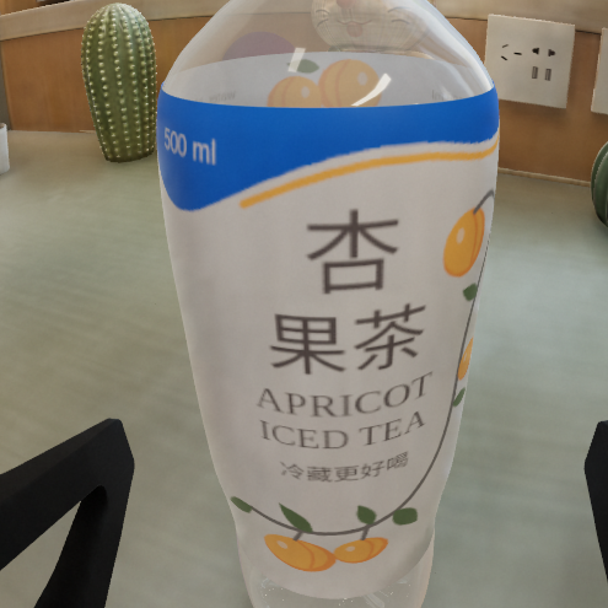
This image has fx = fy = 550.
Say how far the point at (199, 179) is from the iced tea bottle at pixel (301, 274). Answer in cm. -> 2.0 centimetres
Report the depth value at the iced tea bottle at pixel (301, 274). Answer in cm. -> 7.6 centimetres
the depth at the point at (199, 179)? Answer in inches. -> 3.0 inches
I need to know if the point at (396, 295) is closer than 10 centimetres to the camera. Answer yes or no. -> yes
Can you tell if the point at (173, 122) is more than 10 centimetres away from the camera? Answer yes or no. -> no
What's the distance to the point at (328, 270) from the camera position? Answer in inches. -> 3.0 inches
